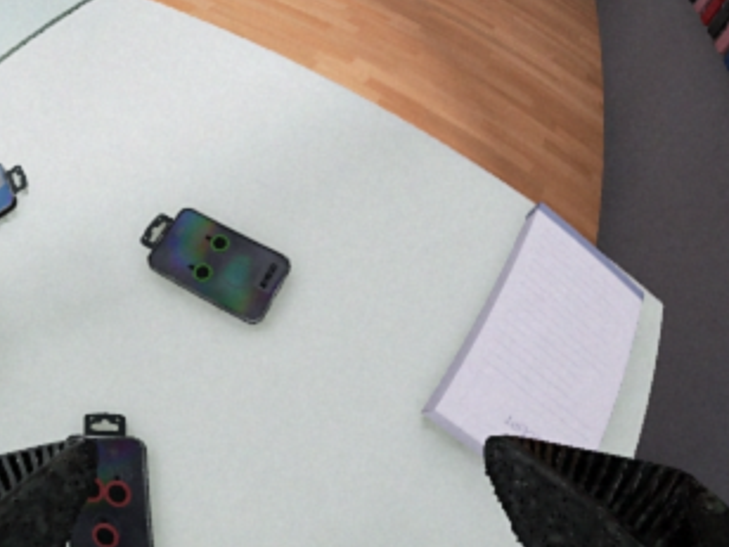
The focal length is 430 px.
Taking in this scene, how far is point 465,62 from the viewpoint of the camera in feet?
5.644

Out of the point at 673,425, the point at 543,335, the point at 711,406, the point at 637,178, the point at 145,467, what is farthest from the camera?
the point at 637,178

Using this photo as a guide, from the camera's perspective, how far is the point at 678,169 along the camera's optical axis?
44.08 inches

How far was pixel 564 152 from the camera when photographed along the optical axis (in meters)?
1.647

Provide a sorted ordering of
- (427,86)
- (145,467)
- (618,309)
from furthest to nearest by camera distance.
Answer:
(427,86)
(618,309)
(145,467)

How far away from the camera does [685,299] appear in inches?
35.12

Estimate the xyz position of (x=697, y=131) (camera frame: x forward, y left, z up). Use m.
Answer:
(1.057, -1.118, 0.406)

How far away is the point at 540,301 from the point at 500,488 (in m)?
0.251

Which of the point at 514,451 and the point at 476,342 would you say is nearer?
the point at 514,451

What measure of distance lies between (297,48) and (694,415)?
1.724 m

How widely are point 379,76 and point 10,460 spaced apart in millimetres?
1681

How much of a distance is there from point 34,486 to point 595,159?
205.2cm

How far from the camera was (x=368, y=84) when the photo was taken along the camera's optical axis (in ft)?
4.919

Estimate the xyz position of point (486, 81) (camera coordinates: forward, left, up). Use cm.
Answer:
(170.0, -56.7, 81.6)

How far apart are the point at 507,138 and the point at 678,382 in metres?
1.114

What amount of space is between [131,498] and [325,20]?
1.875 meters

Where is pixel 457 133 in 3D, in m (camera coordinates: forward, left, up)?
(1.509, -0.362, 0.506)

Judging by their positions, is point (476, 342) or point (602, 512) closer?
point (602, 512)

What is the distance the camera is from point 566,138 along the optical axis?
169.4 cm

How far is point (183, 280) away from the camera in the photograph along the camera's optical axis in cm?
26.7

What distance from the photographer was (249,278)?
281 millimetres

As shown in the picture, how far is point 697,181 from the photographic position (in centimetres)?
100.0

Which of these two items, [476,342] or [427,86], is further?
[427,86]
